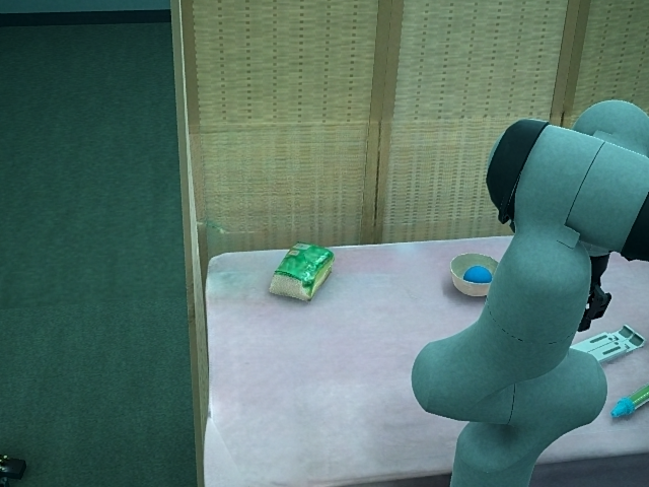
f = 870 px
deeper of the spot at (494, 196) and the foldable laptop stand at pixel (605, 346) - The foldable laptop stand at pixel (605, 346).
real distance the foldable laptop stand at pixel (605, 346) to the spot at (265, 247) - 0.97 metres.
z offset the spot at (265, 247) from the spot at (265, 275) - 0.41 metres.
estimated depth of the spot at (561, 421) - 1.12 metres.
the spot at (338, 420) observed depth - 1.57 metres.
measured depth of the spot at (271, 280) - 1.92 metres.
camera-to-spot at (606, 66) distance - 2.23 metres.
3D dist the spot at (271, 280) to the spot at (606, 66) - 1.05 metres.
